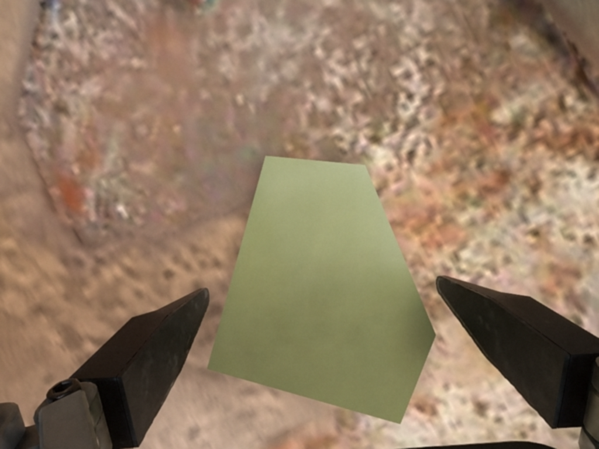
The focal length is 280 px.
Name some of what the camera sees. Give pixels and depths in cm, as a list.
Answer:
- pale green slab [336,297]: 12.6 cm

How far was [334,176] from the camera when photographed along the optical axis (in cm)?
12.3

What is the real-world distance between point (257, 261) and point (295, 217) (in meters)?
0.026

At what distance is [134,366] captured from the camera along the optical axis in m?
0.069

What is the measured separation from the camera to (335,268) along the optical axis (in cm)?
12.6

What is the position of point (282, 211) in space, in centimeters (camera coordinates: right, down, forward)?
(-0.7, -0.5, 12.4)

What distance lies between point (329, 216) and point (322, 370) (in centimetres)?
7.0

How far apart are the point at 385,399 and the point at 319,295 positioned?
57 mm

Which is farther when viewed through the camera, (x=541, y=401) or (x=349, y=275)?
(x=349, y=275)

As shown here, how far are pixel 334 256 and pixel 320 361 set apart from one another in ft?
0.158

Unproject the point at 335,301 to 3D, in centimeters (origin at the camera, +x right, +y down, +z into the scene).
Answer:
(1.6, 3.4, 12.7)

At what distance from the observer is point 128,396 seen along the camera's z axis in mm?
66

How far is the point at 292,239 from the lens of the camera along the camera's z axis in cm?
12.5

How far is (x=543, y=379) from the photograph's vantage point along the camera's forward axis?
69 mm

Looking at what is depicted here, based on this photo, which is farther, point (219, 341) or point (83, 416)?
point (219, 341)

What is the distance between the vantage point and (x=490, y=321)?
88mm

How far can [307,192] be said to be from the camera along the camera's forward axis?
0.124 m

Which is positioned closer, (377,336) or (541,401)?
(541,401)
